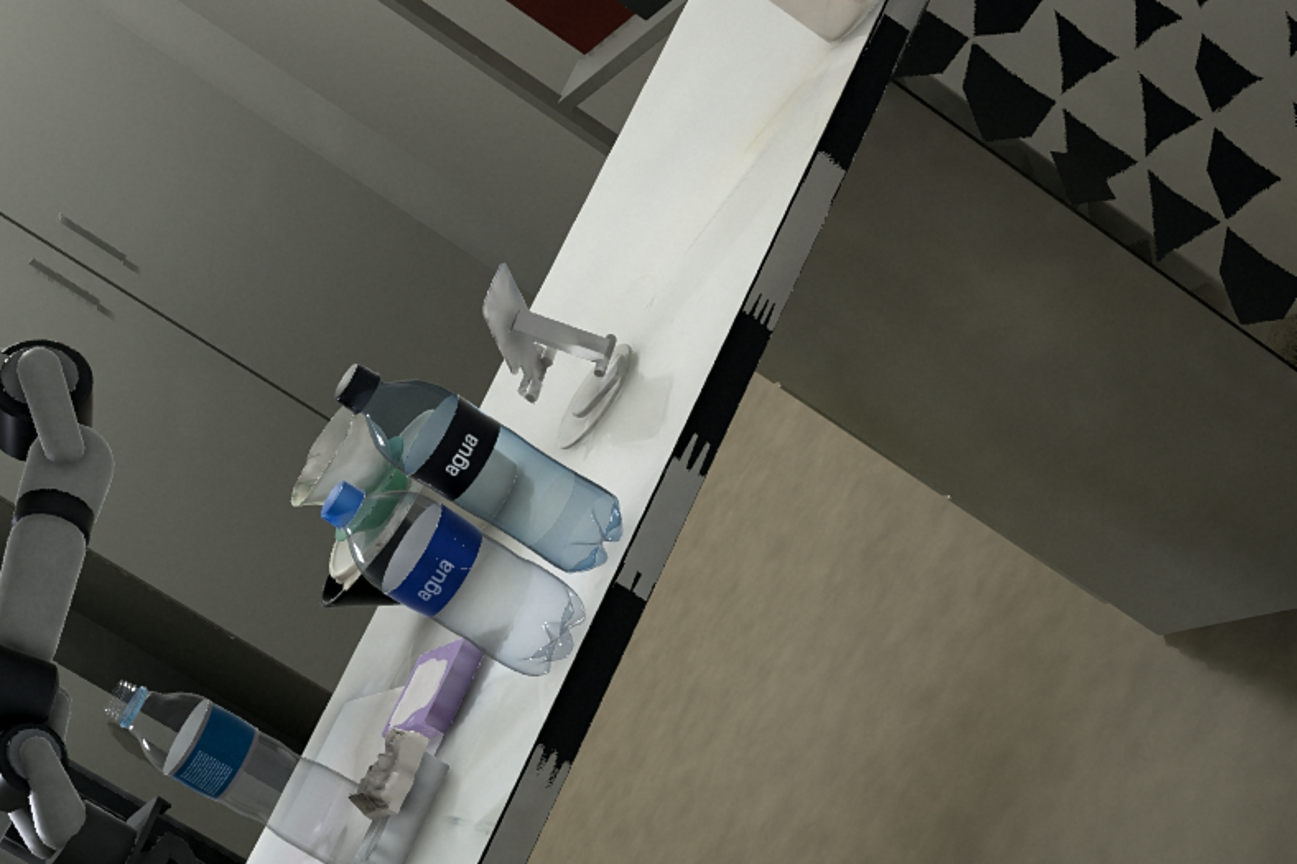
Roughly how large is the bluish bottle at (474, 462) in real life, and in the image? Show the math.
Actual size ≈ 18.9 cm
Endpoints: (372, 397), (602, 543)
Size in pixels = √((602 - 372)² + (543 - 397)²) = 272 px
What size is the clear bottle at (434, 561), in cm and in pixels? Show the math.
Actual size ≈ 17.4 cm
Endpoints: (355, 513), (574, 646)
Size in pixels = √((574 - 355)² + (646 - 513)²) = 256 px
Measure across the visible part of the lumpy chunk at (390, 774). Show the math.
Actual size ≈ 7.0 cm
Endpoints: (366, 816), (415, 732)
Size in pixels = √((415 - 366)² + (816 - 732)²) = 97 px
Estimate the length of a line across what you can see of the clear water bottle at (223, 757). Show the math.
Actual size ≈ 20.9 cm
Endpoints: (110, 693), (363, 836)
Size in pixels = √((363 - 110)² + (836 - 693)²) = 291 px
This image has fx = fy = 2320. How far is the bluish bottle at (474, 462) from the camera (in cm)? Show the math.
Depth = focal length × actual size / size in pixels = 2320 × 18.9 / 272 = 161.2 cm
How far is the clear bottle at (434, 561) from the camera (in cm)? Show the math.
Depth = focal length × actual size / size in pixels = 2320 × 17.4 / 256 = 157.7 cm
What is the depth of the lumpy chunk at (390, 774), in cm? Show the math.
Depth = focal length × actual size / size in pixels = 2320 × 7.0 / 97 = 167.4 cm
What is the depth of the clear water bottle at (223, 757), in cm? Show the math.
Depth = focal length × actual size / size in pixels = 2320 × 20.9 / 291 = 166.6 cm
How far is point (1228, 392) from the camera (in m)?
1.925
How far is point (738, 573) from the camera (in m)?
3.471
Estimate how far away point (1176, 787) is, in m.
2.211
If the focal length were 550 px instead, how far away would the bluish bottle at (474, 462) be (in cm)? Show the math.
Depth = focal length × actual size / size in pixels = 550 × 18.9 / 272 = 38.2 cm
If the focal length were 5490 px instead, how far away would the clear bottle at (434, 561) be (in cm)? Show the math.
Depth = focal length × actual size / size in pixels = 5490 × 17.4 / 256 = 373.1 cm
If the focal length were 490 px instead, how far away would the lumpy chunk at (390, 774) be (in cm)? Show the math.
Depth = focal length × actual size / size in pixels = 490 × 7.0 / 97 = 35.4 cm
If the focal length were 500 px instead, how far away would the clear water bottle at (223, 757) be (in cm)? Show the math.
Depth = focal length × actual size / size in pixels = 500 × 20.9 / 291 = 35.9 cm
